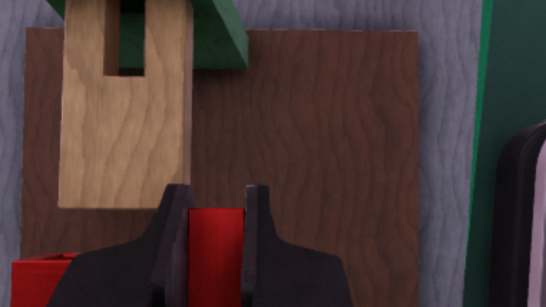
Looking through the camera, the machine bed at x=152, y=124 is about 16.0 cm away.
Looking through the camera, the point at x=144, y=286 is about 8.6 cm away.
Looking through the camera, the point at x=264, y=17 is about 27.6 cm away.
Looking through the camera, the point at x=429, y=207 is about 27.2 cm away.
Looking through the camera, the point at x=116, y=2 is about 17.4 cm away.
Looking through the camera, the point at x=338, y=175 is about 26.1 cm away.
